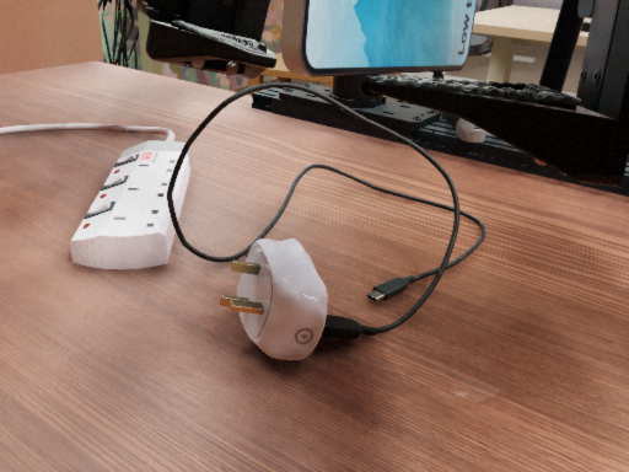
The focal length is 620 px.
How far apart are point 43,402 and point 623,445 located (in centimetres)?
27.8

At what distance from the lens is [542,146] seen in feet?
0.62

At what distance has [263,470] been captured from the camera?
0.27m

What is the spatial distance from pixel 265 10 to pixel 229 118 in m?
0.41

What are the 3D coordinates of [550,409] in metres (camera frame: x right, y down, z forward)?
(0.119, 0.088, 0.312)

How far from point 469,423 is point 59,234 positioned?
32.5 cm

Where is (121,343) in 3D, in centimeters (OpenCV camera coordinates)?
(-10.8, 6.0, 34.5)

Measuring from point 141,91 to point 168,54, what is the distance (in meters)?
0.58

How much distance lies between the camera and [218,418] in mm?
295

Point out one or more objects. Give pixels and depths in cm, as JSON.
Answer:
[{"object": "black usb-c plug", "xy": [390, 291], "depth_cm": 39.6}, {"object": "black charger cable", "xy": [350, 112], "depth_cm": 42.2}, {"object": "white charger adapter", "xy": [289, 314], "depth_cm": 31.4}, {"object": "black usb plug", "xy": [337, 325], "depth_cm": 34.5}]

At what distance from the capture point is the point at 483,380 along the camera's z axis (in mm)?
330

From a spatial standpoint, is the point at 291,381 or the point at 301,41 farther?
the point at 291,381

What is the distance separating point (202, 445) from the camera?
0.916ft

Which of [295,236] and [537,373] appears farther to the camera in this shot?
[295,236]

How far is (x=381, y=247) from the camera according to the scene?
467 millimetres

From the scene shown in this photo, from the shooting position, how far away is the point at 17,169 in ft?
1.90

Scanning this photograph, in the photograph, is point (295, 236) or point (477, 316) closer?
point (477, 316)

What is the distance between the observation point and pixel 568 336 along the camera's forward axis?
0.37m
